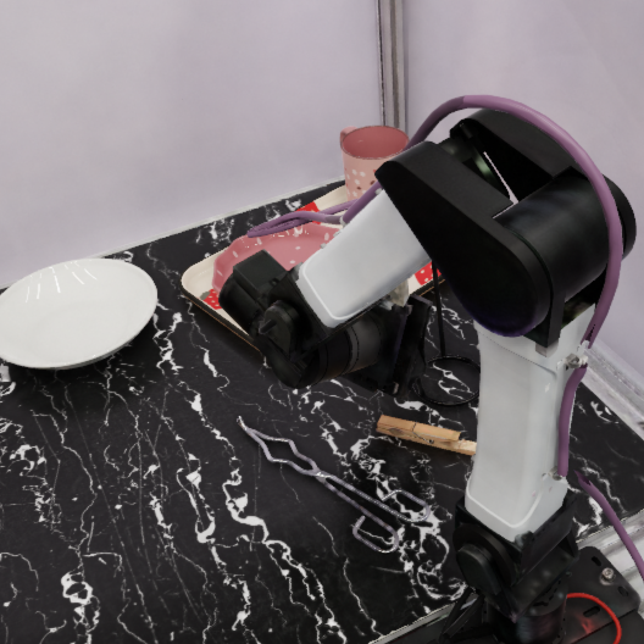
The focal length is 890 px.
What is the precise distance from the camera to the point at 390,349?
82.5 centimetres

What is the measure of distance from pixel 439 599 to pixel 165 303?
0.552m

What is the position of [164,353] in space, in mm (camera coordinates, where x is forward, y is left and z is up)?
(1069, 189, -38)

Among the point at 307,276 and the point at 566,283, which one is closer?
the point at 566,283

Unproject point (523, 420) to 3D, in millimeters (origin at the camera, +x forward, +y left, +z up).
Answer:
(556, -128, -62)

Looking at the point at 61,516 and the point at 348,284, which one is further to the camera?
the point at 61,516

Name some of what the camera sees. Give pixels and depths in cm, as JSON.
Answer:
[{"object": "wooden clamp", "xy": [444, 437], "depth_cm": 90.0}, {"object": "white round plate", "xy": [49, 318], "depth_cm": 112.9}]

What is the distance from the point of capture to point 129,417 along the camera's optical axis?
98.8cm

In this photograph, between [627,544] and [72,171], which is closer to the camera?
[627,544]

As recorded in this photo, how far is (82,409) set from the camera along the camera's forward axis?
3.298 ft

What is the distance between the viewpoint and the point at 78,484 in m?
0.917

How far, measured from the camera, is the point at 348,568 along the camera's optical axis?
807 mm

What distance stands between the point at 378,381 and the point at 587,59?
0.420m

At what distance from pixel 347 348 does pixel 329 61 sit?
0.661m

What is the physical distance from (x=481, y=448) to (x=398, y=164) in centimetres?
22.1

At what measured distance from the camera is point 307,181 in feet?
4.588

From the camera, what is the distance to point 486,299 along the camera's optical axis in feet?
1.613

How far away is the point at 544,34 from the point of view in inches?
39.47
